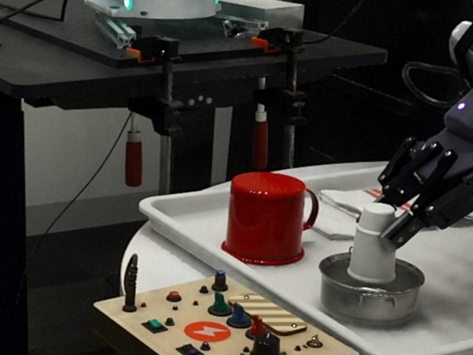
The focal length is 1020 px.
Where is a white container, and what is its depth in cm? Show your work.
Position in the image: (377, 258)
Endpoints: (371, 202), (371, 283)
Span in pixels = 283 - 202 = 81 px
True span ≈ 7.6 cm
Depth = focal length × true span / span in pixels = 1020 × 7.6 / 81 = 95.7 cm
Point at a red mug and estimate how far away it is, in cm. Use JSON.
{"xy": [274, 206], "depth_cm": 106.5}
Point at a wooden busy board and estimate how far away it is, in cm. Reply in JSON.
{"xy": [227, 341], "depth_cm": 86.3}
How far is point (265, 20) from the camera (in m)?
1.58
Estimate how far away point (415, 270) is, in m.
0.99
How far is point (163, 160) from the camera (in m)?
1.35
